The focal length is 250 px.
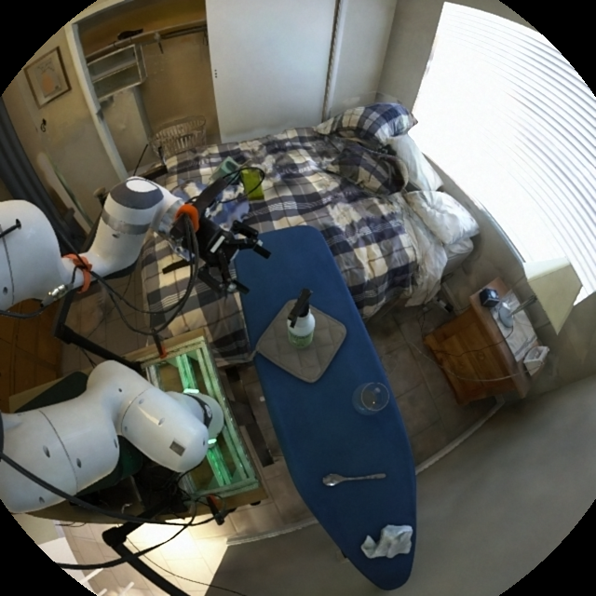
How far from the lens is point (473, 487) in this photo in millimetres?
683

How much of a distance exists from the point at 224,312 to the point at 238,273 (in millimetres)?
217

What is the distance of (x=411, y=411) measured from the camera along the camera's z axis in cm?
143.3

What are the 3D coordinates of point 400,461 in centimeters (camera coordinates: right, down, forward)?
(28.7, 45.6, 54.5)

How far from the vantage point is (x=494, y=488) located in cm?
57.3

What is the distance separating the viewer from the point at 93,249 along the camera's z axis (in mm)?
324

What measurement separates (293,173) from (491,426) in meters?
2.12

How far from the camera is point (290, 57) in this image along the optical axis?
1265 mm

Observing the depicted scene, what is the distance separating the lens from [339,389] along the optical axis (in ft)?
2.13

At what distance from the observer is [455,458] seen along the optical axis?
1.07 meters

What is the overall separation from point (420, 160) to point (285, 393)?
5.340 feet

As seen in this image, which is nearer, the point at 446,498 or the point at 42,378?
the point at 446,498

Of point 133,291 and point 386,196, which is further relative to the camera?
point 133,291

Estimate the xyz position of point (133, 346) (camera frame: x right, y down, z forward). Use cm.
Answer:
(-120.3, 35.8, 151.4)

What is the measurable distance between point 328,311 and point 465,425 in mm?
1578

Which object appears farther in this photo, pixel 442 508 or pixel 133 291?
pixel 133 291

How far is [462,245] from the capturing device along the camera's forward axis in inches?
50.25
